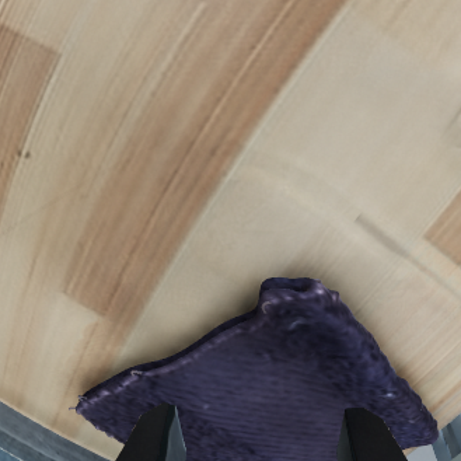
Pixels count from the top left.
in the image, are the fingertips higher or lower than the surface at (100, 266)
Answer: Lower
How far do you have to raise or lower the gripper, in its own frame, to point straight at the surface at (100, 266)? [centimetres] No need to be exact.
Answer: 5 up
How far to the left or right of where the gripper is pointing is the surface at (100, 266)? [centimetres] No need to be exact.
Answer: 5 left
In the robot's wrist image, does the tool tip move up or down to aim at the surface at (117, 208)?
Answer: up
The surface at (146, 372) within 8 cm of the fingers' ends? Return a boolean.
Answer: True
